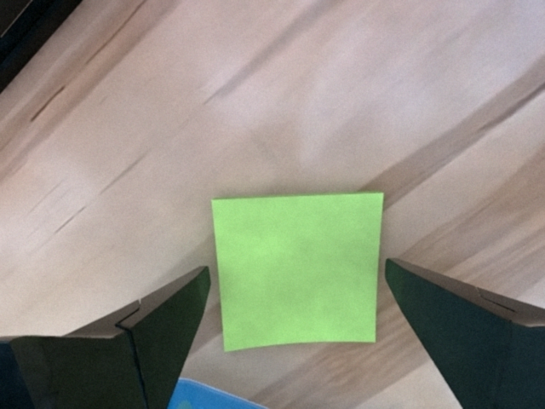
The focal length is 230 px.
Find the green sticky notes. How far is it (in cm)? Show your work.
Location: (326, 238)
Edge pixels: (219, 274), (377, 264)
Apparent size = √((377 - 219)² + (274 - 264)²) = 158 px
Real size ≈ 7.5 cm
Depth = focal length · real size / apparent size = 230 · 7.5 / 158 = 10.9 cm
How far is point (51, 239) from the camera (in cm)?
10.9
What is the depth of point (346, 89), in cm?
9.6
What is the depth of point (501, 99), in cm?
9.8
